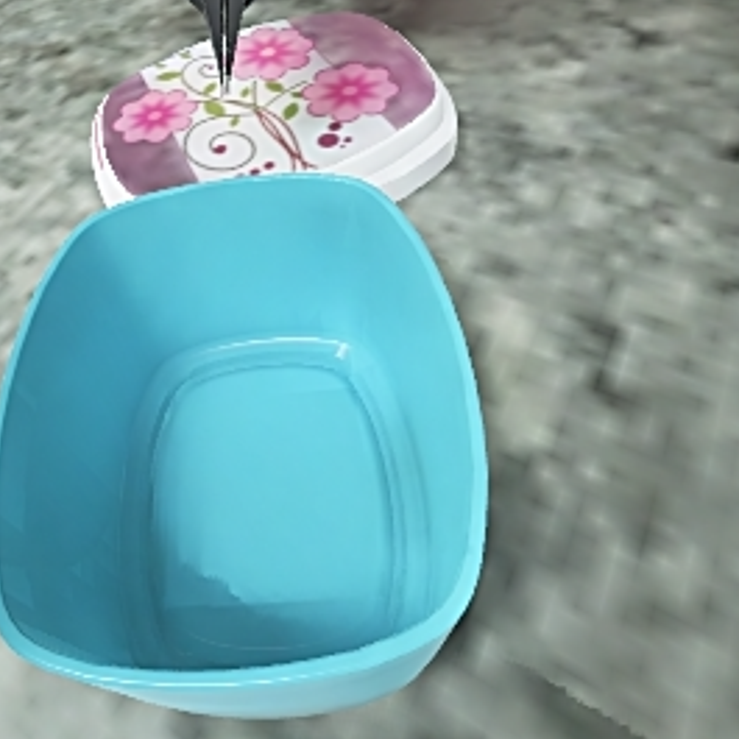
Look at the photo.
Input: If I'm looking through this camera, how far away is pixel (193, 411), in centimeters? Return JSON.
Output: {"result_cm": 25.1}
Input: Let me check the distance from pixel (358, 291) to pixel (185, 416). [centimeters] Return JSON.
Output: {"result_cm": 7.5}
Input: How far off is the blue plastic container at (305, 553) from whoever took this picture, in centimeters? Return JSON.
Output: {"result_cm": 22.7}
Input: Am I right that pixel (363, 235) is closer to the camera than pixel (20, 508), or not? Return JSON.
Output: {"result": false}
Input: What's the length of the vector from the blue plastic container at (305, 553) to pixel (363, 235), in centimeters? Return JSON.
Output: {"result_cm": 9.5}
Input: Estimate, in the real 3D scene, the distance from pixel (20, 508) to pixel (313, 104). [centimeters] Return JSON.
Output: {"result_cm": 21.3}
